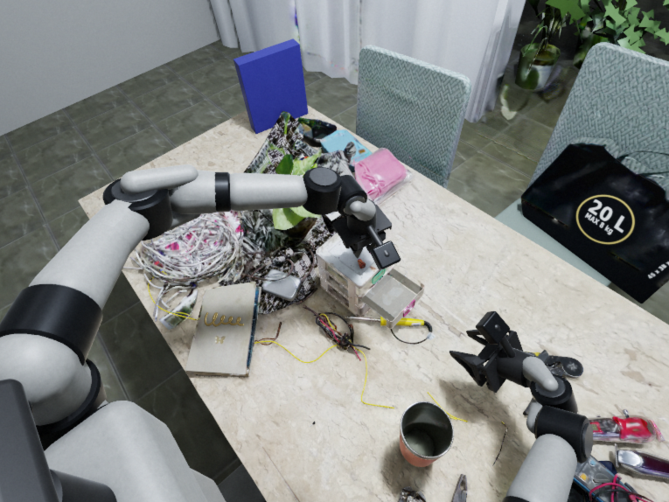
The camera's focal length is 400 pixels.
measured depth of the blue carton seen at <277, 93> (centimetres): 137.5
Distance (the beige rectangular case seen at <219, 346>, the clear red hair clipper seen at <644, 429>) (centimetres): 85.1
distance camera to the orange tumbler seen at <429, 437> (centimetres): 82.2
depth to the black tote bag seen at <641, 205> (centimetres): 115.5
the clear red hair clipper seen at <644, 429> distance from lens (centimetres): 78.9
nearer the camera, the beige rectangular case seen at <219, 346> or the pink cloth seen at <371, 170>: beige rectangular case
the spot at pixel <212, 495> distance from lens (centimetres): 65.0
